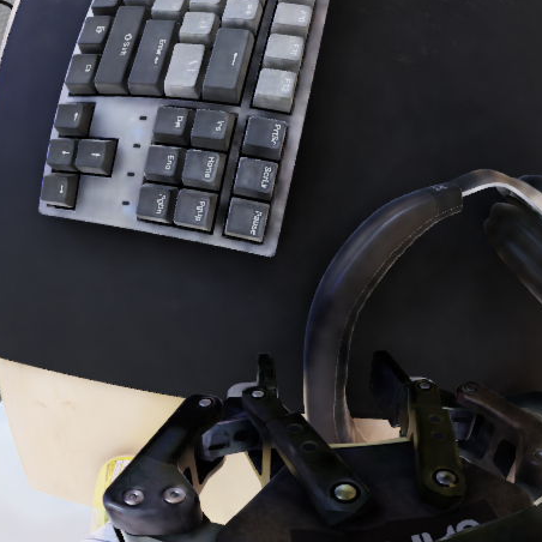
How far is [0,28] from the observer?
77.3 cm

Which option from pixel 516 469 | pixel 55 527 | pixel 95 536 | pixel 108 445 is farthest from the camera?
pixel 55 527

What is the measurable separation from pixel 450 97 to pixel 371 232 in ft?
0.390

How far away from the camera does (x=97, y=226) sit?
0.178 m

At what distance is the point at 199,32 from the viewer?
0.436ft

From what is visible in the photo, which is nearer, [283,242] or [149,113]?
[149,113]

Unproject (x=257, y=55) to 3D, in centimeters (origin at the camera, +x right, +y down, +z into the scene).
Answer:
(-0.6, -10.3, 14.4)

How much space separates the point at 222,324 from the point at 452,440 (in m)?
0.137

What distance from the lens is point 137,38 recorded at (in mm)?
137

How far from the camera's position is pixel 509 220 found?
134 mm

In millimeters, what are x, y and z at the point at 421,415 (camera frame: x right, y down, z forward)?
(47, 43, 92)

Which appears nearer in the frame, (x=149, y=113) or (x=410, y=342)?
(x=149, y=113)

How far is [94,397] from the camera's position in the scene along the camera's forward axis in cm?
20.0

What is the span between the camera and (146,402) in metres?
0.201

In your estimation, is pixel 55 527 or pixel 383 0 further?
pixel 55 527

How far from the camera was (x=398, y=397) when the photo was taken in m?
0.127

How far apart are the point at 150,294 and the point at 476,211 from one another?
0.199 meters

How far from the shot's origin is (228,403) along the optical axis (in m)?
0.119

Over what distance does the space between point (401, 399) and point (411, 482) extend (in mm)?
58

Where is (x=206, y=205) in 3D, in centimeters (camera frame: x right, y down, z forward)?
(-2.7, -2.8, 14.3)

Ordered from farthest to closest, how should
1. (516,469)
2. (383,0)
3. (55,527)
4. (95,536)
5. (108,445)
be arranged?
1. (55,527)
2. (108,445)
3. (383,0)
4. (95,536)
5. (516,469)

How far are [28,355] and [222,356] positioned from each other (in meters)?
0.137

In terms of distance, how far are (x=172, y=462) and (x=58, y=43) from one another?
0.237 metres
